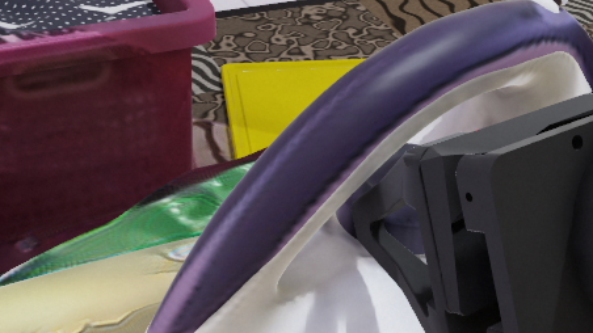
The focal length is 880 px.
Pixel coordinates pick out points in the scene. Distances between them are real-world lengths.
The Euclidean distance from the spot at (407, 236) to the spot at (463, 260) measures 7.9 cm.
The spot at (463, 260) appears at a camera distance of 23.3 cm.
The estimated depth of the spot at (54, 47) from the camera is 94.5 cm.
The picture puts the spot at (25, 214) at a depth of 108.7 cm.
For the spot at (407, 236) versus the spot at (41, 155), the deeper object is the spot at (41, 155).
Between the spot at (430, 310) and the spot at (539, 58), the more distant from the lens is the spot at (539, 58).
